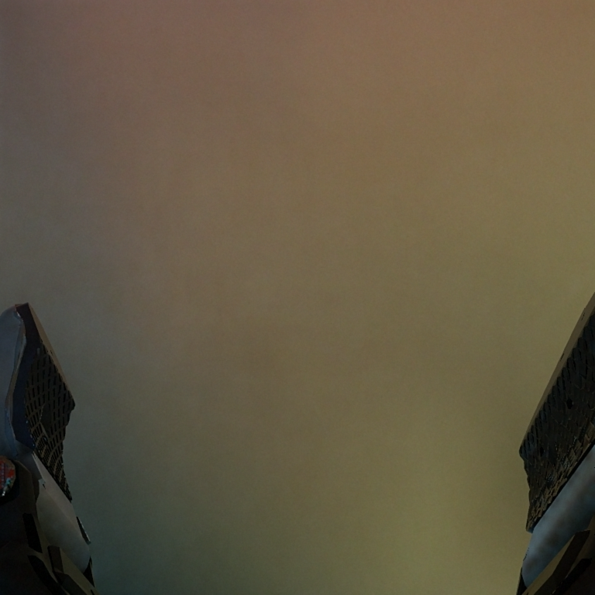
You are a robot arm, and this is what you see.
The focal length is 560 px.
Q: How far back from the lens is the spot at column 593, row 111?
A: 25.5 cm
Q: How far from the camera would you say the spot at column 454, row 140 is?
A: 25.7 cm
Q: I'm wondering how far the spot at column 354, row 65 is from the spot at column 507, row 279.
A: 12.1 cm
Q: Could you estimate how far the spot at column 354, row 65 is from the camera?
A: 25.6 cm
Q: Can you estimate how far the spot at column 454, row 140 is from the spot at column 419, row 481?
A: 16.1 cm
Q: Let me know the depth of the spot at column 419, row 481.
A: 26.7 cm
